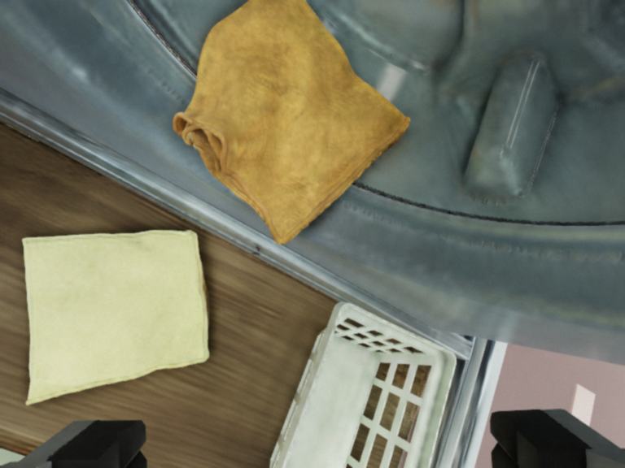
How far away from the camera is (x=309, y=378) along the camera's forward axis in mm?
222

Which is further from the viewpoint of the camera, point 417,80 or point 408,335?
point 408,335

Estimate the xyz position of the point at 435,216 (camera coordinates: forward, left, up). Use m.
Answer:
(0.179, -0.063, 0.009)

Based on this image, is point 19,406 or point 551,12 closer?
point 551,12

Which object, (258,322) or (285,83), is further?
(258,322)

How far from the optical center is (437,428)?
0.796 feet

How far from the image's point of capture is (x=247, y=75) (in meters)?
0.158

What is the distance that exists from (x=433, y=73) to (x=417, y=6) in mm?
38

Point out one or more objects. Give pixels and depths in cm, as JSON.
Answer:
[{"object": "white plastic basket", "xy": [320, 435], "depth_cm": 27.6}, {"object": "orange cloth", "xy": [264, 87], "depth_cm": 16.0}, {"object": "yellow cloth", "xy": [120, 317], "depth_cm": 23.0}]

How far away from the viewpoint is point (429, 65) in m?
0.207

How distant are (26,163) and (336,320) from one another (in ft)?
0.739

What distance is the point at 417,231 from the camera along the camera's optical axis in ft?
0.627

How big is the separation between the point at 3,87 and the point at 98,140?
2.07 inches

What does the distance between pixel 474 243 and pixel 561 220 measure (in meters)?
0.038

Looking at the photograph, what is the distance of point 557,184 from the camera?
15.6 centimetres

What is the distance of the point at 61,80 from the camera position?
5.79 inches

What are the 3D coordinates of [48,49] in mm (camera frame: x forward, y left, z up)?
(132, 100, 70)

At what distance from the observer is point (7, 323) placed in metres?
0.215
